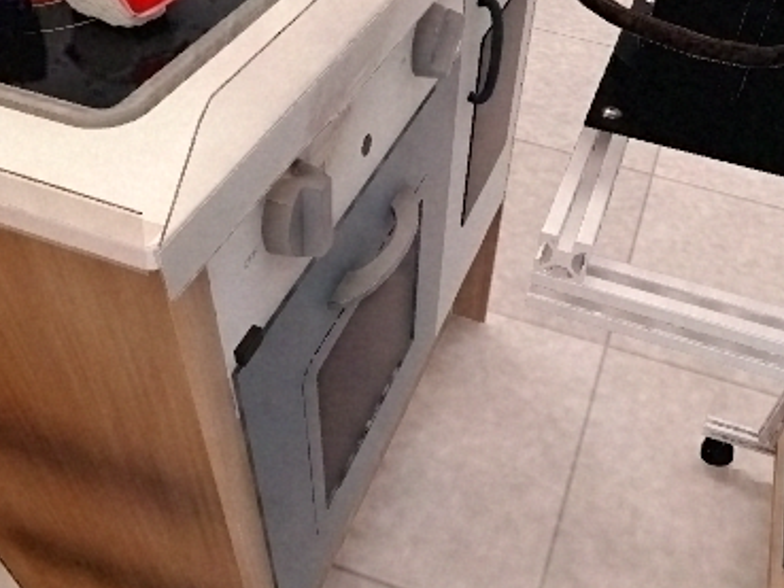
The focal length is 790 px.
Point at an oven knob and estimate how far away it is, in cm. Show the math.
Position in the image: (432, 60)
Endpoints: (424, 78), (446, 6)
Size in the image = sqrt((446 - 424)**2 + (78 - 6)**2) = 75 px
True size ~ 4.3 cm
Depth = focal length * true size / size in the image = 790 * 4.3 / 75 = 45.3 cm
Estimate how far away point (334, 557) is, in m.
0.896
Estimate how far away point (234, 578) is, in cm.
53.4
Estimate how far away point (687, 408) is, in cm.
110.2
